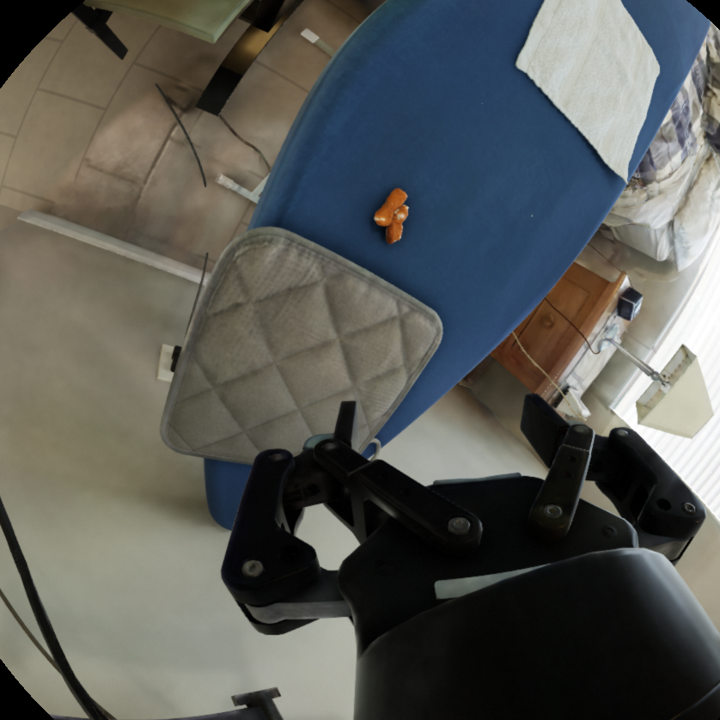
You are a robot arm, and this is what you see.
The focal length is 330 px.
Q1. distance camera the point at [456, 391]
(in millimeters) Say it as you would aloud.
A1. One thousand six hundred twenty-three millimetres.

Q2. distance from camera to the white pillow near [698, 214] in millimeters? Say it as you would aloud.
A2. Six hundred fifty millimetres.

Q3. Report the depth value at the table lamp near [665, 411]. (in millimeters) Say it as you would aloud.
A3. Seven hundred twenty-seven millimetres.

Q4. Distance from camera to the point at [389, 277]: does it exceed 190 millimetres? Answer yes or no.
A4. Yes.

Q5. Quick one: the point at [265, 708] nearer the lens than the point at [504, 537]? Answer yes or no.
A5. No.

